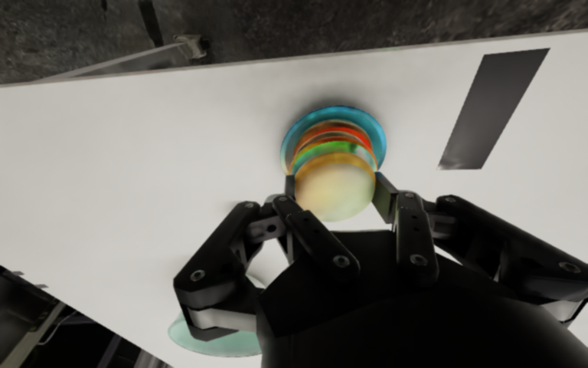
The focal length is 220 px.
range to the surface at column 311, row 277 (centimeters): 7.4
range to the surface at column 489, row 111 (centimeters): 18.9
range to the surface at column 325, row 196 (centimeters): 15.6
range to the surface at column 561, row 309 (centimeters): 7.2
